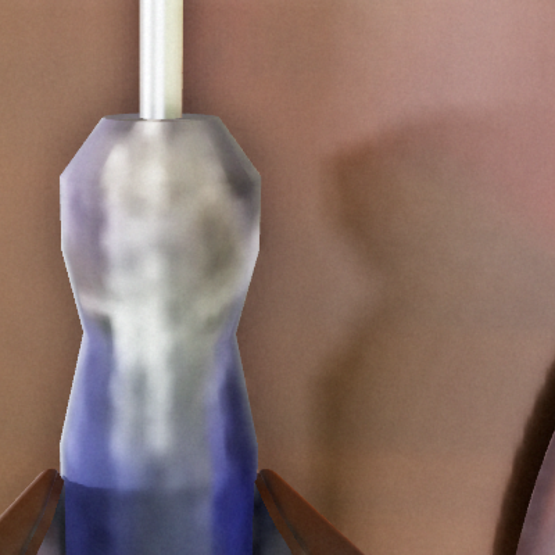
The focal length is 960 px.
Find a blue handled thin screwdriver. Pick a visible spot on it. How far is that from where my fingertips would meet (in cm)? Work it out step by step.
Where the fingertips would meet: pixel (149, 493), depth ≈ 11.4 cm
Blue handled thin screwdriver: pixel (156, 375), depth ≈ 9.7 cm
Forward = object depth - fingertip depth = 9.7 - 11.4 = -1.7 cm
Right of the fingertips ≈ 0.1 cm
Down from the fingertips ≈ -1.6 cm
Straight-line distance = sqrt(forward^2 + right^2 + down^2) = sqrt((-1.7)^2 + 0.1^2 + (-1.6)^2) = 2.3 cm
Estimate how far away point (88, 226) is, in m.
0.094
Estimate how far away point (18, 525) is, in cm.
8.8
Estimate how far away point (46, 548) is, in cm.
8.8
